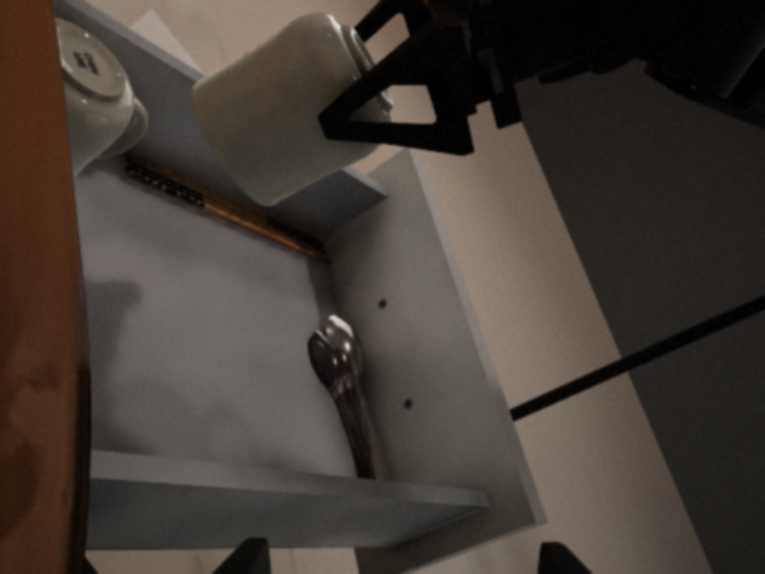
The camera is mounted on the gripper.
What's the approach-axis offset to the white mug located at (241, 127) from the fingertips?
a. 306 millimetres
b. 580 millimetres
a
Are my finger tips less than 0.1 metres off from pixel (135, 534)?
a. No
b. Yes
a
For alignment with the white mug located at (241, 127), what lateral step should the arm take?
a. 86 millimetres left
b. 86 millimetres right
a
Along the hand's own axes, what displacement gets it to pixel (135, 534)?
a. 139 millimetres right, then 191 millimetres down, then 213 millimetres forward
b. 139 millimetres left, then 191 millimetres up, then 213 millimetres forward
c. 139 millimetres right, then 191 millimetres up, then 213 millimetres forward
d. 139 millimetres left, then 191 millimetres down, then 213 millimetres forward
d
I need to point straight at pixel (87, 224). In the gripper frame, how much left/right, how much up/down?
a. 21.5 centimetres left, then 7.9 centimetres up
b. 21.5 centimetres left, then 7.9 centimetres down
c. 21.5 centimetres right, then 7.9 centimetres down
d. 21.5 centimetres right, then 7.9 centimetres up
b
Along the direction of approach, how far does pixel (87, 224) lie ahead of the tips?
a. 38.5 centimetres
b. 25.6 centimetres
a
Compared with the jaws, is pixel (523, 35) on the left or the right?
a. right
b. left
a
